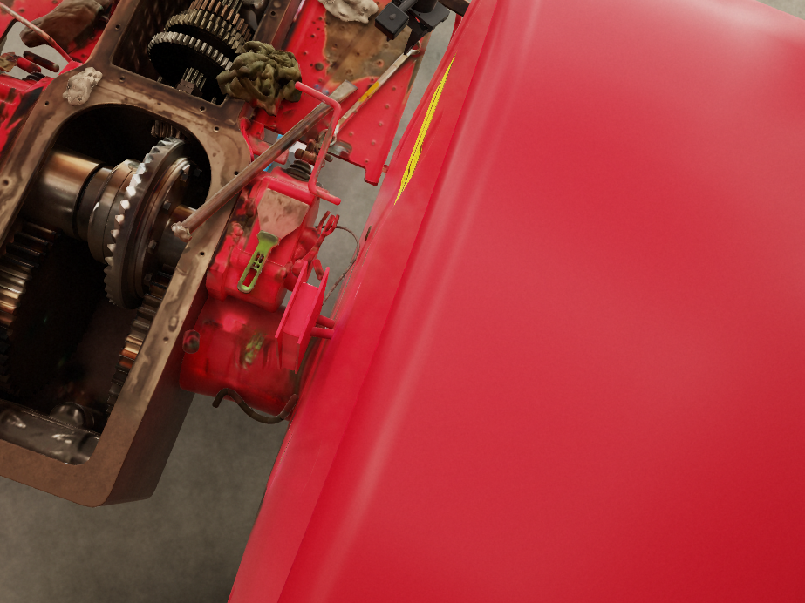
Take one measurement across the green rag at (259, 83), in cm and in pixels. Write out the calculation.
Actual size ≈ 11.0 cm
Opposite edges: (250, 106), (274, 49)
Size in pixels = √((274 − 250)² + (106 − 49)²) = 62 px
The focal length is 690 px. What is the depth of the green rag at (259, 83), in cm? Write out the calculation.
Distance = focal length × actual size / size in pixels = 690 × 11.0 / 62 = 122.4 cm
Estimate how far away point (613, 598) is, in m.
0.467
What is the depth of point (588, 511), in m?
0.470
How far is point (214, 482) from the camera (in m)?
1.937
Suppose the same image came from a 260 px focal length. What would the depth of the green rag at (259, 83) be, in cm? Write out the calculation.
Distance = focal length × actual size / size in pixels = 260 × 11.0 / 62 = 46.1 cm
